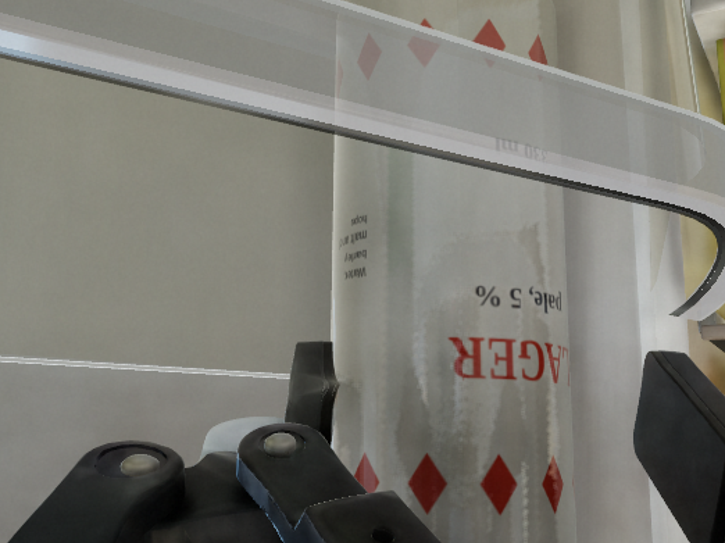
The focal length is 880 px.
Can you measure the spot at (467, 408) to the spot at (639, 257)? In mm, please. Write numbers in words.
Fifty-seven millimetres.
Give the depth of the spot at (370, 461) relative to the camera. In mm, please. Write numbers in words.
One hundred eighty-four millimetres.
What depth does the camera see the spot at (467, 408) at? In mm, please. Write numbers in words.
One hundred eighty millimetres.
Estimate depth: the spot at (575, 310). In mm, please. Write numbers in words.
Two hundred twelve millimetres.
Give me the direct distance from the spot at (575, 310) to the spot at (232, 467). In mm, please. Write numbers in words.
One hundred fourteen millimetres.
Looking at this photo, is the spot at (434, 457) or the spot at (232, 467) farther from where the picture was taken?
The spot at (434, 457).
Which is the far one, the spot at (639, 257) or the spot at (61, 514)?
The spot at (639, 257).
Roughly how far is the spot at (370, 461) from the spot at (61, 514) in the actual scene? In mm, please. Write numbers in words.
Ninety millimetres.
